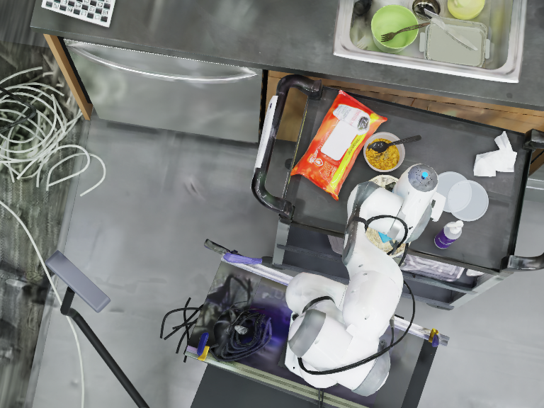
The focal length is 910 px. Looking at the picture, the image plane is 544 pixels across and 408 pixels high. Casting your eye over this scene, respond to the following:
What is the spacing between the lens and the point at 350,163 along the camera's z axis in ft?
8.438

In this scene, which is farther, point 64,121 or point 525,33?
point 64,121

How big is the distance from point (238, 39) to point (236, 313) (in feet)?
2.613

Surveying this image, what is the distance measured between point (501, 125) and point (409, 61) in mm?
444

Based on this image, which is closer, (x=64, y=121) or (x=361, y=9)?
(x=361, y=9)

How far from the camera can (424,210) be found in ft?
6.750

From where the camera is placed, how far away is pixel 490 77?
8.669 ft

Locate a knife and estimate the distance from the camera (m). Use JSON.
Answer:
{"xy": [467, 43], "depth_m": 2.793}

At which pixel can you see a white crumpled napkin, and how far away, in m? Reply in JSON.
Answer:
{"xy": [497, 159], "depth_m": 2.594}

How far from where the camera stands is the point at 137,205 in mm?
3403

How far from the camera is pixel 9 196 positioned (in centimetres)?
339.4

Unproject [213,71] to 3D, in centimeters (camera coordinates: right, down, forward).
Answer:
(-17.5, -39.9, 272.8)

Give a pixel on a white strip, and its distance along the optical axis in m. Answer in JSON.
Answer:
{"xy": [268, 122], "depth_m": 2.509}

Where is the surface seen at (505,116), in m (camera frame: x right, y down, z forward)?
(0.724, -0.271, 2.817)

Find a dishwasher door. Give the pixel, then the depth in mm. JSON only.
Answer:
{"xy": [139, 88], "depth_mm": 2968}

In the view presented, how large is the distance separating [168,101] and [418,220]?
49.85 inches

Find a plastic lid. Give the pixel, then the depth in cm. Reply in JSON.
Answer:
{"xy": [476, 199], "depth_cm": 258.0}

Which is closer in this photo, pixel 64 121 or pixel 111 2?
pixel 111 2

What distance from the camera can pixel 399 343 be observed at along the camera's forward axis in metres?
2.500

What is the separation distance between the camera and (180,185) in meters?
3.427

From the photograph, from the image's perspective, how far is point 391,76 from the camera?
8.651 ft

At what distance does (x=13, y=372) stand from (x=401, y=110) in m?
1.672
